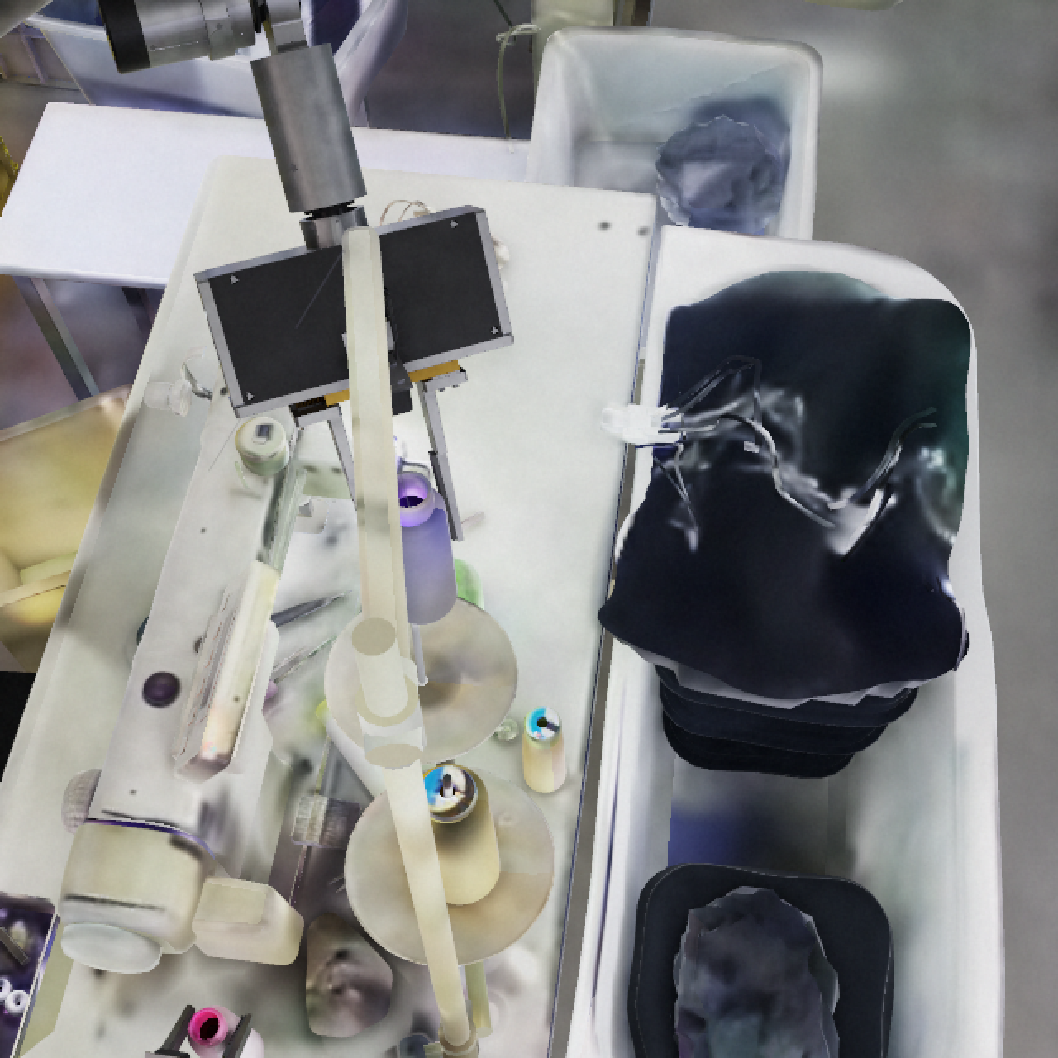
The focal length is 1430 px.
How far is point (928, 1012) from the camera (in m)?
1.24
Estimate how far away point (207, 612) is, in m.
1.11
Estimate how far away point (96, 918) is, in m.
1.02
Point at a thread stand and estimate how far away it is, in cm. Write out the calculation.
Location: (390, 848)
Endpoints: (330, 651), (505, 632)
Size in the image = sqrt((505 - 330)^2 + (651 - 632)^2) = 176 px
Physical size ≈ 12.3 cm
Distance from the camera = focal length * physical size / size in the image = 1430 * 12.3 / 176 = 99.9 cm
